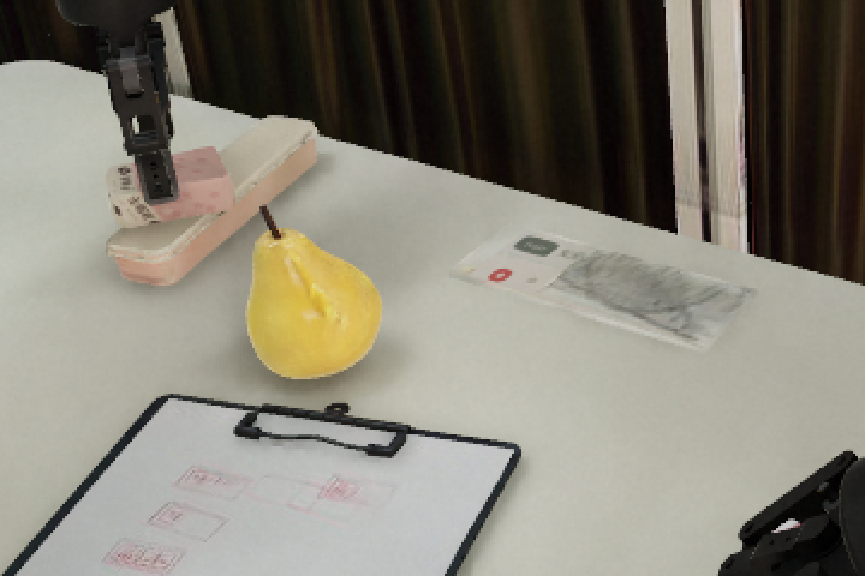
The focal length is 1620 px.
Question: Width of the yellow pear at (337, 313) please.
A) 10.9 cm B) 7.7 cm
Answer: B)

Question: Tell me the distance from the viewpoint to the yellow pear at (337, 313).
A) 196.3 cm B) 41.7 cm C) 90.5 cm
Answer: C)

